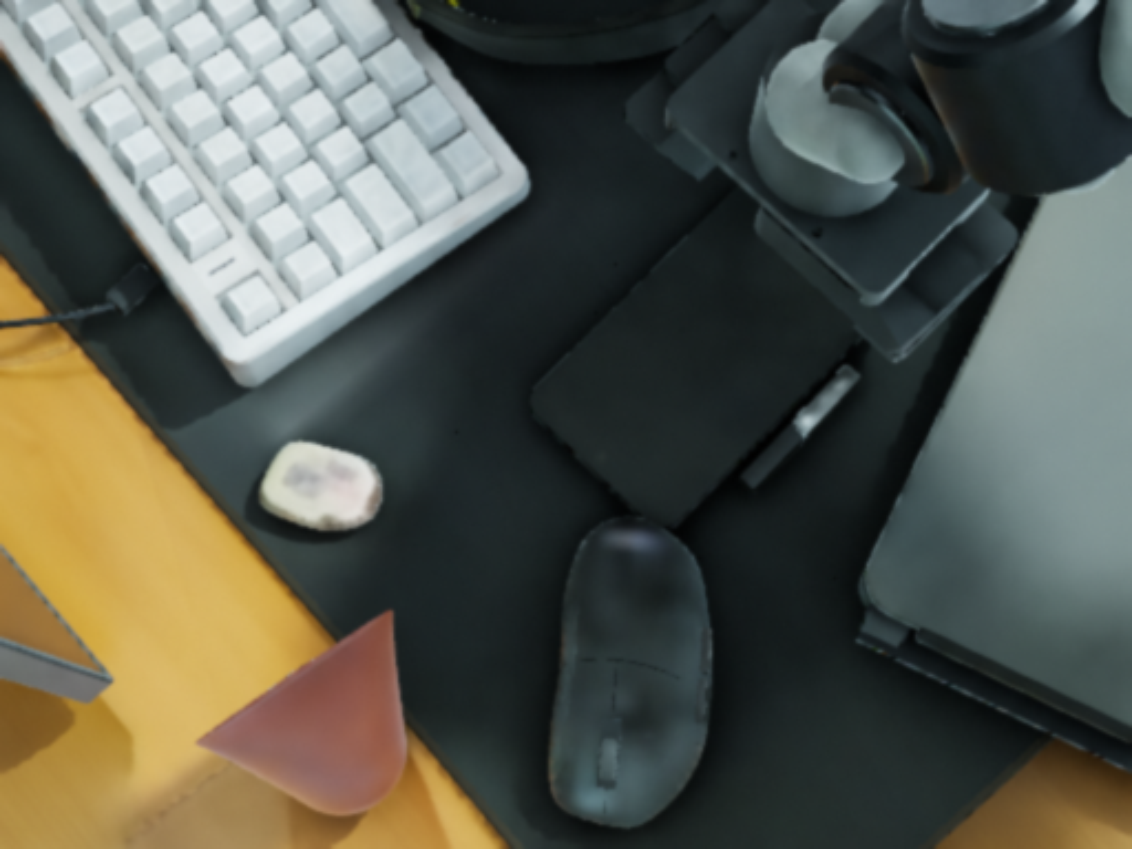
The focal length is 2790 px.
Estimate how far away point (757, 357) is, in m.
1.064
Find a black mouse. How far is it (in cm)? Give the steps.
Location: (615, 726)
Opposite edges: (619, 826), (650, 521)
Span in the image = √((650 − 619)² + (826 − 521)²) = 307 px
Actual span ≈ 11.3 cm
Distance = focal length × actual span / span in the image = 2790 × 11.3 / 307 = 102.7 cm
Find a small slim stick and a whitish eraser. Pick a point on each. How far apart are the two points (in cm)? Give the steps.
Small slim stick: pixel (761, 467), depth ≈ 105.4 cm
Whitish eraser: pixel (317, 496), depth ≈ 105.2 cm
Gap in the image plane ≈ 16.8 cm
Depth gap = 105.4 − 105.2 = 0.2 cm
Straight-line distance = √(gap in the image plane² + depth gap²) = √(16.8² + 0.2²) = 16.8 cm
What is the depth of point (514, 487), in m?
1.065
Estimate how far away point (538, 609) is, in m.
1.054
